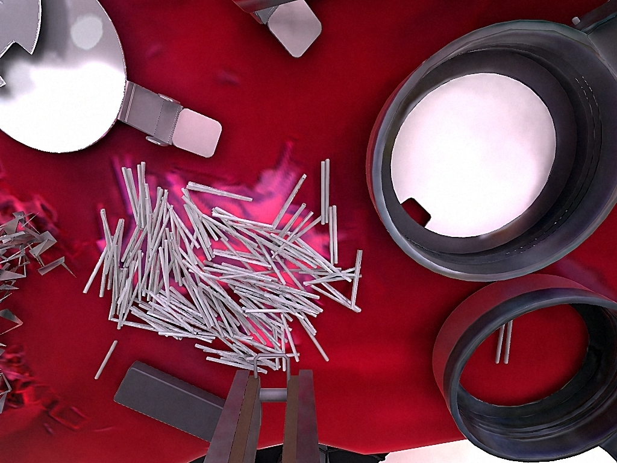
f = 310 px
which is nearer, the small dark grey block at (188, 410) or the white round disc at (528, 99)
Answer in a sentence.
In the comparison between the small dark grey block at (188, 410) and the white round disc at (528, 99), the closer to the camera is the white round disc.
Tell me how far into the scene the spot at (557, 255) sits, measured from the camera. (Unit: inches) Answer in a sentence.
In camera coordinates, the spot at (557, 255) has a depth of 3.8 inches.
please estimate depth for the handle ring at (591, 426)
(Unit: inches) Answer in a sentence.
The handle ring at (591, 426) sits 4.8 inches from the camera.
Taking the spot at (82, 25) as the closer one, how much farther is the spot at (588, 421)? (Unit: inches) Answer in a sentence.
The spot at (588, 421) is farther from the camera than the spot at (82, 25) by 1.0 inches.
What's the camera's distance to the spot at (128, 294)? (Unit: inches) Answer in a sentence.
In camera coordinates, the spot at (128, 294) has a depth of 4.8 inches.
